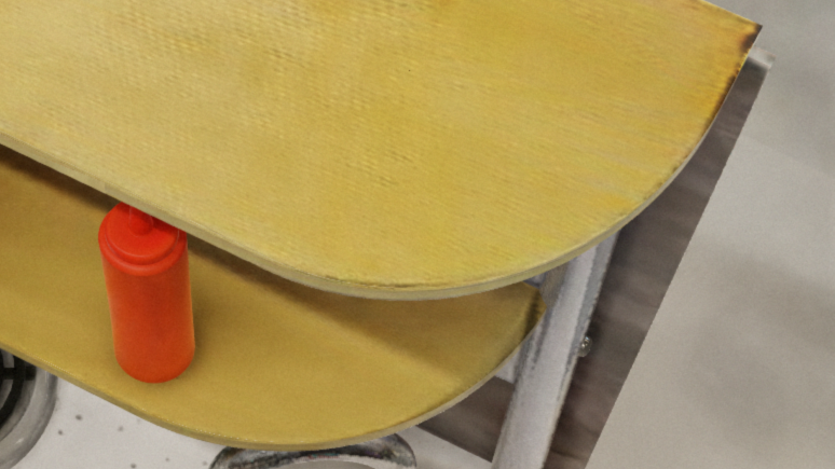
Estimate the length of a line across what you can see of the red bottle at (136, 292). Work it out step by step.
Real size ≈ 3.4 cm
Opposite edges: (107, 295), (190, 288)
Apparent size = √((190 − 107)² + (295 − 288)²) = 83 px
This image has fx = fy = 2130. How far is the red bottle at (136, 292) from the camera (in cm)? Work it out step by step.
Distance from the camera = focal length × real size ÷ apparent size = 2130 × 3.4 ÷ 83 = 87.3 cm
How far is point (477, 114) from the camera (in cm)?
75.6
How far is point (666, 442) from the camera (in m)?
1.784
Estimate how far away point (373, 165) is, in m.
0.745
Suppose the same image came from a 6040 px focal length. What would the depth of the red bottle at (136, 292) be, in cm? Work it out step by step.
Distance from the camera = focal length × real size ÷ apparent size = 6040 × 3.4 ÷ 83 = 247.4 cm
